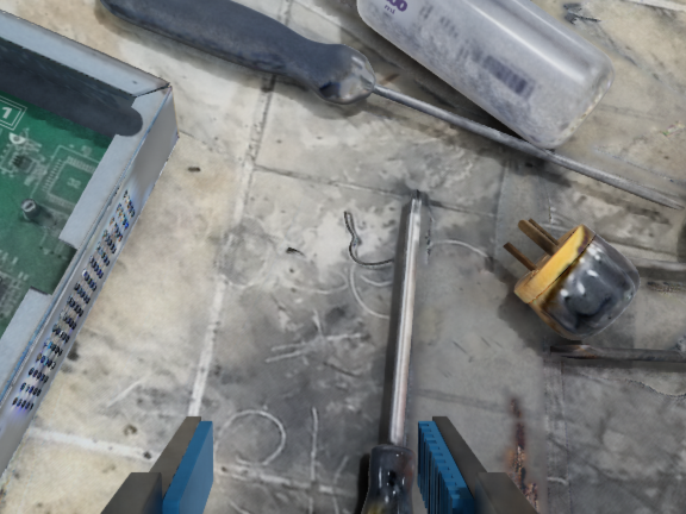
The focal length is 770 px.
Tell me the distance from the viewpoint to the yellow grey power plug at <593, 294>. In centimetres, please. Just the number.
27.1

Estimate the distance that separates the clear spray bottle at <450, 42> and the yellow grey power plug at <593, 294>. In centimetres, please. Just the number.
10.7

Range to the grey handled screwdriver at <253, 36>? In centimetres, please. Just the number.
29.8

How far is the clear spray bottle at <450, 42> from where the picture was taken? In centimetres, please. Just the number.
29.4

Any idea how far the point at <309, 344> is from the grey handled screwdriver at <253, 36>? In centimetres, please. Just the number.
12.1

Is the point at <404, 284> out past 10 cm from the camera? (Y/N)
Y

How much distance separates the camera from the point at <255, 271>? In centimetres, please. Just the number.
29.4

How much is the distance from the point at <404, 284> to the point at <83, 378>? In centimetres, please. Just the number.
12.1

